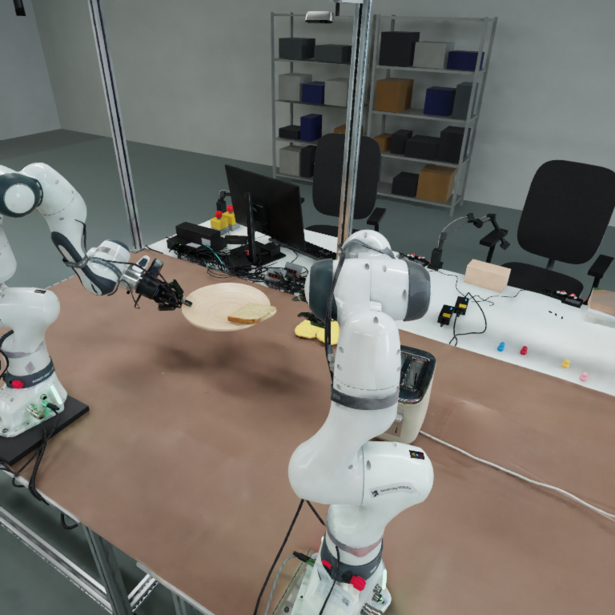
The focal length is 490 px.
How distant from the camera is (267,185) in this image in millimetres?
2251

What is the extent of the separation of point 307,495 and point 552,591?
0.64m

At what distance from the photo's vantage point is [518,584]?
106.3 cm

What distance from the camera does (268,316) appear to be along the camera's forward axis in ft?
5.17

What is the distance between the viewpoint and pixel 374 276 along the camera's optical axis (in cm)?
80.3

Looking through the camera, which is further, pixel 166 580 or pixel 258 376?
pixel 258 376

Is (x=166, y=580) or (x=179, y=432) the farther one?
(x=179, y=432)

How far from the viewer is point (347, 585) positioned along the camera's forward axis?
930mm

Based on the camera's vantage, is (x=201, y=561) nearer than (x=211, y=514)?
Yes

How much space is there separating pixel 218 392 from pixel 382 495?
0.86 m

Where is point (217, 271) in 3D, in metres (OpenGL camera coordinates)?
(-0.427, 0.169, -2.307)

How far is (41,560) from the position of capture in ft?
6.09

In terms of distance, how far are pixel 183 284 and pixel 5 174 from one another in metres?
1.09

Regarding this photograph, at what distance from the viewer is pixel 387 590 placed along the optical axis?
3.330 ft

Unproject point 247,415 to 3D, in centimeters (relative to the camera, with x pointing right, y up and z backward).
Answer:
(-18.3, -33.0, -149.2)

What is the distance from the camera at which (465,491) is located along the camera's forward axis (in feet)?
4.16

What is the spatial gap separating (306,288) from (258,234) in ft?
6.41

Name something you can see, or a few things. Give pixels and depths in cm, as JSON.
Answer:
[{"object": "light tan block", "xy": [496, 281], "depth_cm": 218.9}, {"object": "black rectangular box", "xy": [184, 233], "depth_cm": 249.9}, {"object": "monitor", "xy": [267, 195], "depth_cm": 228.0}, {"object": "cream round plate", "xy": [230, 295], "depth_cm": 176.4}]
